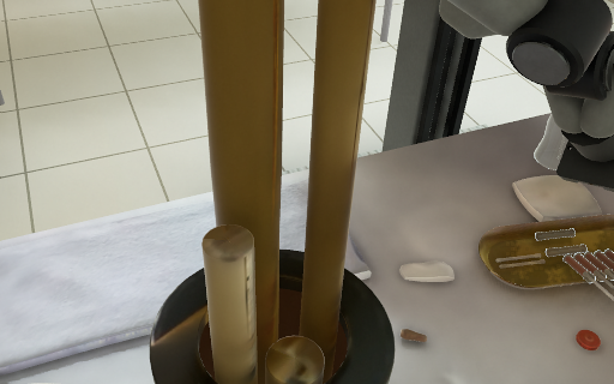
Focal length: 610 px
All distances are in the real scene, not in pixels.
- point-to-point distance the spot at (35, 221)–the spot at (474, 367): 166.9 cm
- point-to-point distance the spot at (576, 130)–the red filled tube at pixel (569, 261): 15.1 cm
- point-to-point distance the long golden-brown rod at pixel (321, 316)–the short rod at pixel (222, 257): 11.0 cm
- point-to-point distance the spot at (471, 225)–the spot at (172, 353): 41.8 cm
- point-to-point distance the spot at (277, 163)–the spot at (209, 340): 21.4 cm
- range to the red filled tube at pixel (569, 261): 63.7 cm
